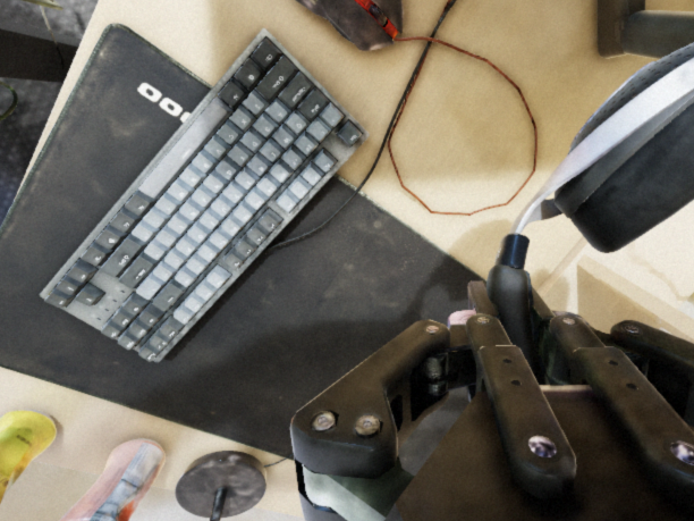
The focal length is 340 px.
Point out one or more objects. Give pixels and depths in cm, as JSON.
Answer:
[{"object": "black desk lamp", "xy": [221, 484], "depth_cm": 56.2}]

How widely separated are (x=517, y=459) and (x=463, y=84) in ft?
1.266

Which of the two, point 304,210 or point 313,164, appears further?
point 304,210

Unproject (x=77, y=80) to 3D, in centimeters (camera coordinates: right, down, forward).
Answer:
(-23.2, -16.7, 35.7)

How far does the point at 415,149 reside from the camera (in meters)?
0.379

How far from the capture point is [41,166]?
39.0 centimetres

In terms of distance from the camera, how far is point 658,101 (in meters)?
0.099

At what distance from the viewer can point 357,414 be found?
0.082 m

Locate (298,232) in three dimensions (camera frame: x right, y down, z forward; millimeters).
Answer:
(-45, -36, 418)

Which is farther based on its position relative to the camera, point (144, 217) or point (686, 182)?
point (144, 217)

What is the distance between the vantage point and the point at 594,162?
120mm

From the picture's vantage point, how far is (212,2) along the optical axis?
330mm

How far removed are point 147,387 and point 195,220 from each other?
0.249 metres

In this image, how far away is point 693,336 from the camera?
267mm

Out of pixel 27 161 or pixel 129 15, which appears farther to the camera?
pixel 27 161

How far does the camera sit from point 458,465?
6.7 centimetres

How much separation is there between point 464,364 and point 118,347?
0.477m

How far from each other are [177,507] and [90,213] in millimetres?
772
